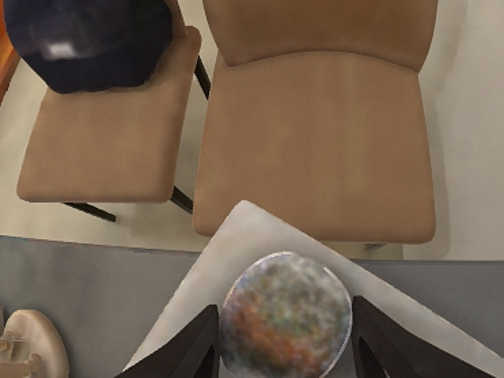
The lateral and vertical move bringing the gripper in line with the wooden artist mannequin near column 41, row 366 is 18.9 cm to the left and 9.9 cm down.
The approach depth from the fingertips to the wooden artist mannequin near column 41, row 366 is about 2.6 cm.
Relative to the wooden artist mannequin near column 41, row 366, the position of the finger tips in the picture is higher.
